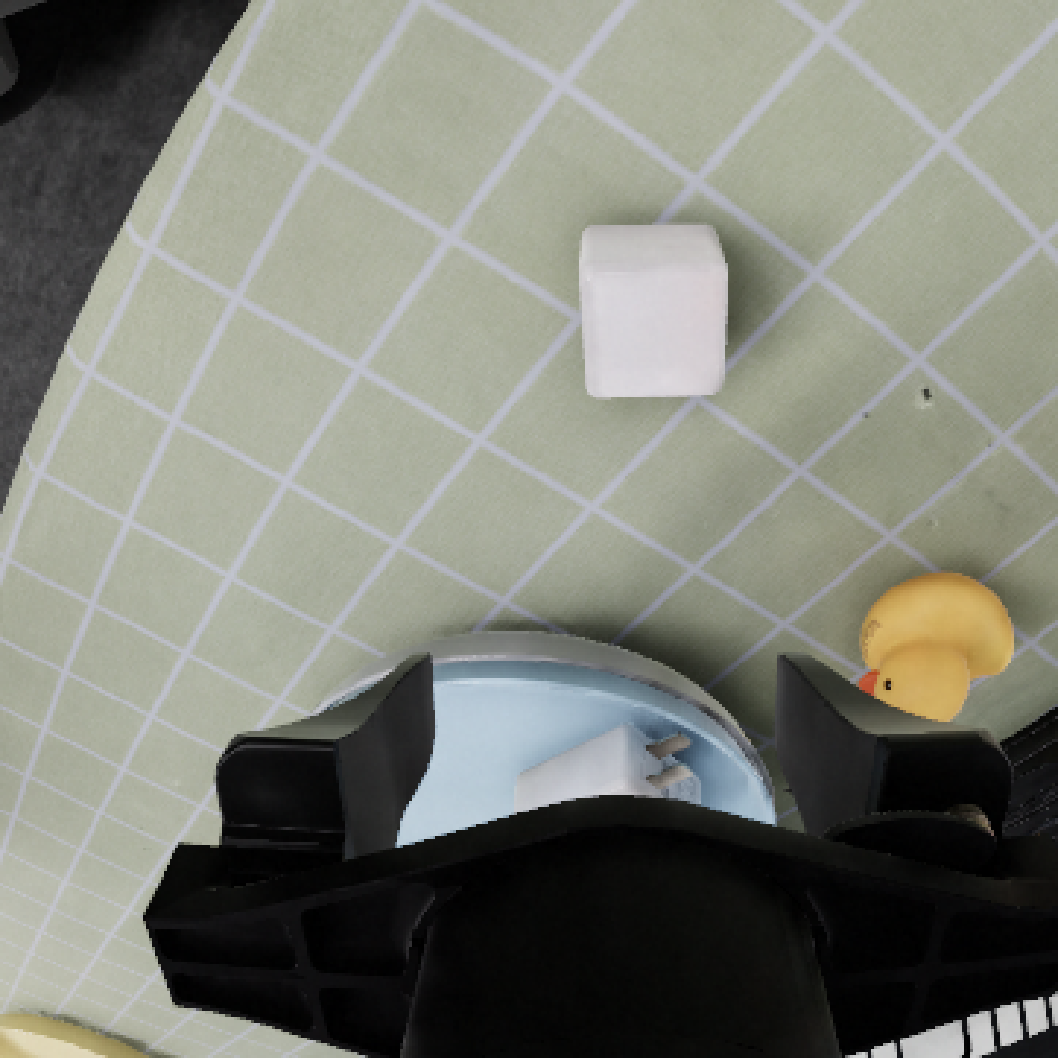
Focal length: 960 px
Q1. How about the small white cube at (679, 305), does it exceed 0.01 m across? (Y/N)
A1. Y.

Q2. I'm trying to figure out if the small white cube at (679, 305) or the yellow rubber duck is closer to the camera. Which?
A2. The small white cube is nearer.

